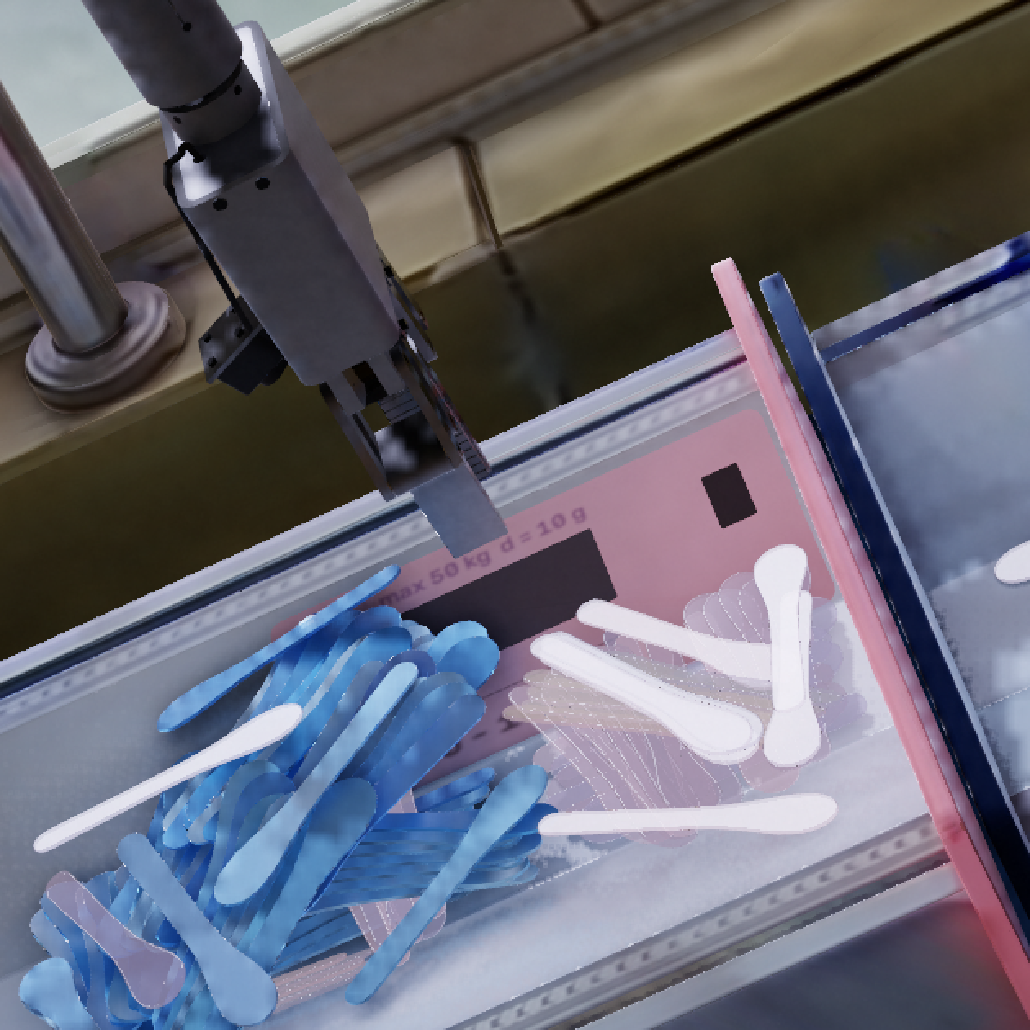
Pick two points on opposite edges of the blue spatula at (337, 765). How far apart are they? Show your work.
True span ≈ 11.9 cm
Edges: (220, 904), (418, 671)
Span in pixels = √((418 - 220)² + (904 - 671)²) = 306 px
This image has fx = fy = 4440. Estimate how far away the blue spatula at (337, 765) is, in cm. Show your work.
Distance = focal length × true span / span in pixels = 4440 × 11.9 / 306 = 172.7 cm
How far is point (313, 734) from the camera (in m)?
1.744
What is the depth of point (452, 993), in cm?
162.7
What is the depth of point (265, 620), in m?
1.821
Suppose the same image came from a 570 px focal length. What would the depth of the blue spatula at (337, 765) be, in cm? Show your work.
Distance = focal length × true span / span in pixels = 570 × 11.9 / 306 = 22.2 cm
